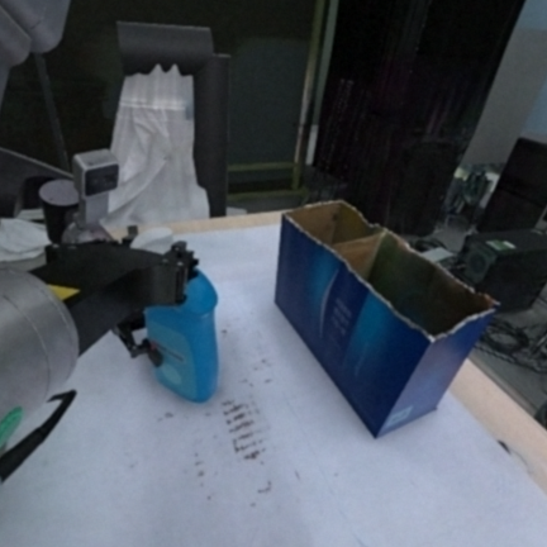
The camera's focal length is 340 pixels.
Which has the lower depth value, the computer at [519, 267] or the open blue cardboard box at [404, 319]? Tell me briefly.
The open blue cardboard box.
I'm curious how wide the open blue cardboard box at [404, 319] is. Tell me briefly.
25.4 cm wide.
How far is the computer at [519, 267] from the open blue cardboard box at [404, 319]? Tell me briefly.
The distance is about 152.7 cm.
